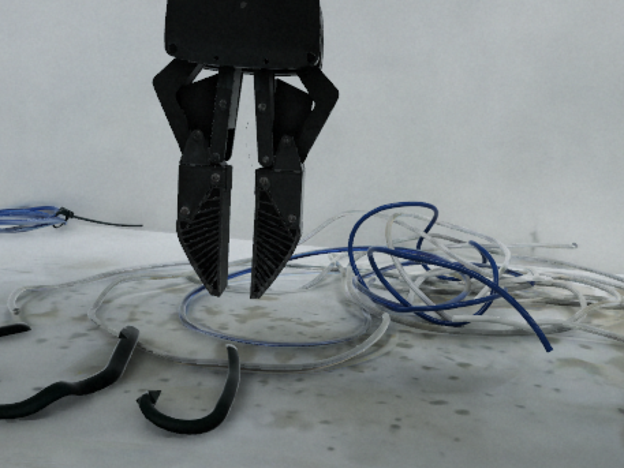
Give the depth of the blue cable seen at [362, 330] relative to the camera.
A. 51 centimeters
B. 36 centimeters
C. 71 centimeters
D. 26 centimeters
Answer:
A
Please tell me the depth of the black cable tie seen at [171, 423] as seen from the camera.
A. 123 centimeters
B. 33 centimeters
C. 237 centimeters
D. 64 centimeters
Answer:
B
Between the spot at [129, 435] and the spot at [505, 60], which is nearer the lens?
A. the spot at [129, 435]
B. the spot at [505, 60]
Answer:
A
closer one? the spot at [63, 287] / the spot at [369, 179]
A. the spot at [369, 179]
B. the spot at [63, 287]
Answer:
B
